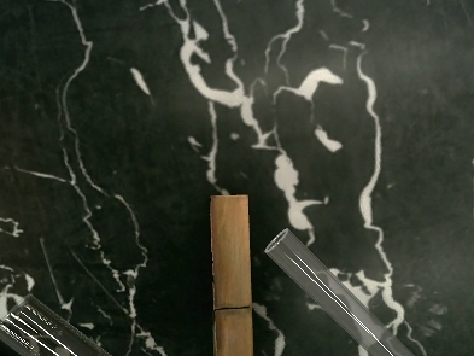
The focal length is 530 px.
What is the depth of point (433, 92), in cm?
19.1
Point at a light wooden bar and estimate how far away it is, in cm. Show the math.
Position in the image: (226, 342)
Opposite edges: (213, 332), (253, 331)
Size in pixels = √((253 − 213)² + (332 − 331)²) = 40 px
Real size ≈ 1.3 cm
Distance from the camera = focal length × real size ÷ size in pixels = 530 × 1.3 ÷ 40 = 17.2 cm
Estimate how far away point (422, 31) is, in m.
0.187
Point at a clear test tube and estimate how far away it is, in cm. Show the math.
Position in the image: (326, 290)
Opposite edges: (335, 319), (356, 298)
Size in pixels = √((356 − 335)² + (319 − 298)²) = 30 px
Real size ≈ 1.1 cm
Distance from the camera = focal length × real size ÷ size in pixels = 530 × 1.1 ÷ 30 = 19.4 cm
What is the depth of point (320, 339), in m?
0.207
